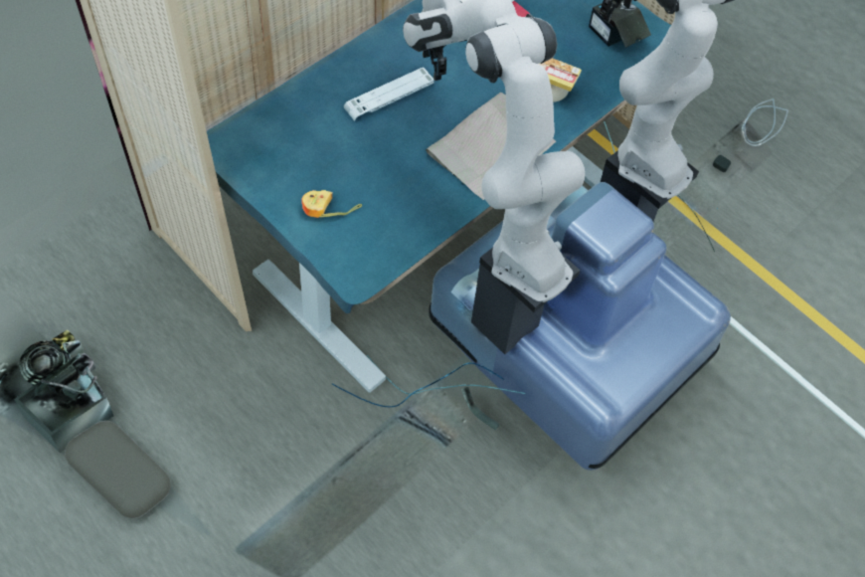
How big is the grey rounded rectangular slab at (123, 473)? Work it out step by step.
Real size ≈ 31.5 cm
Edges: (81, 432), (155, 505)
Apparent size = √((155 - 81)² + (505 - 432)²) = 104 px
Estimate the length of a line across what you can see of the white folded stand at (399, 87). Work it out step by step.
Real size ≈ 27.7 cm
Edges: (348, 112), (429, 73)
Apparent size = √((429 - 348)² + (112 - 73)²) = 90 px
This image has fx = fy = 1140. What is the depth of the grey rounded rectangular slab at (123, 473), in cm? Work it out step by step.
Depth = focal length × real size / apparent size = 1140 × 31.5 / 104 = 345.3 cm
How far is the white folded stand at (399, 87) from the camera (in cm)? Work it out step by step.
Depth = focal length × real size / apparent size = 1140 × 27.7 / 90 = 350.9 cm
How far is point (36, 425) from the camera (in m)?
3.307
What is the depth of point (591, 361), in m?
3.269
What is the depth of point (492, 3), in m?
2.669
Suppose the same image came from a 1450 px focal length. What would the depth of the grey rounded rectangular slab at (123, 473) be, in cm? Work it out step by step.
Depth = focal length × real size / apparent size = 1450 × 31.5 / 104 = 439.2 cm
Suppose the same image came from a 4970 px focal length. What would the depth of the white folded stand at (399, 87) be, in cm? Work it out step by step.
Depth = focal length × real size / apparent size = 4970 × 27.7 / 90 = 1529.7 cm
